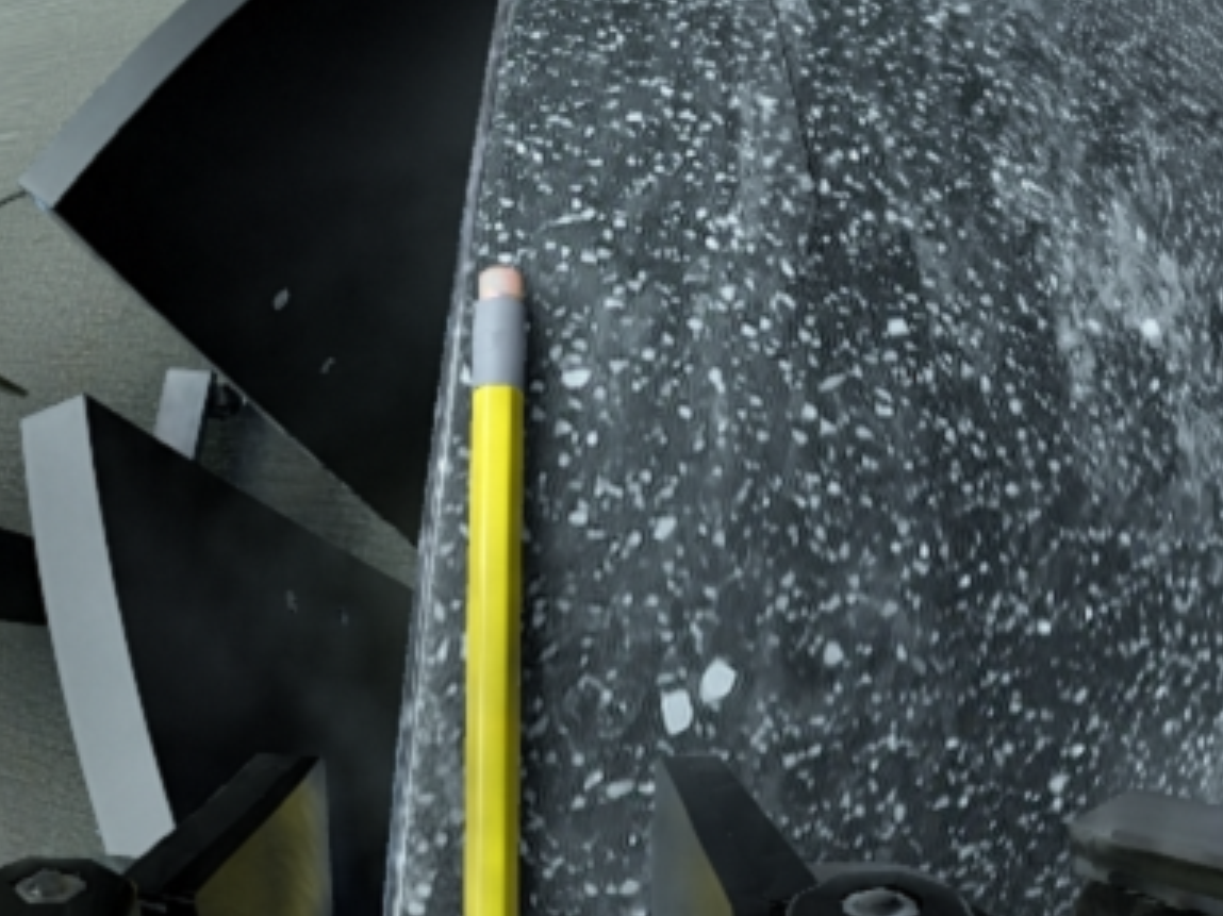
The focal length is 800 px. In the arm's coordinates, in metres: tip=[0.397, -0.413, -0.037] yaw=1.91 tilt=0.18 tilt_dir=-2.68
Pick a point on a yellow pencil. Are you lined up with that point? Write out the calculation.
Yellow pencil: pixel (499, 473)
Where the gripper would land: (500, 812)
Offset right in the picture ~ -0.001 m
Offset up in the picture ~ 0.046 m
Picture right, in the arm's axes = (cos(yaw), sin(yaw)) = (cos(1.91), sin(1.91)) = (-0.333, 0.943)
Picture up, in the arm's axes = (-sin(yaw), cos(yaw)) = (-0.943, -0.333)
Move = offset right * picture right + offset up * picture up = -0.001 * (-0.333, 0.943) + 0.046 * (-0.943, -0.333) = (-0.043, -0.016) m
New position = tip + move = (0.397, -0.413) + (-0.043, -0.016) = (0.354, -0.429) m
Distance to move = sqrt((-0.043)**2 + (-0.016)**2) = 0.046 m
Lined up (within 0.02 m)? 0.046 >= 0.02, so no
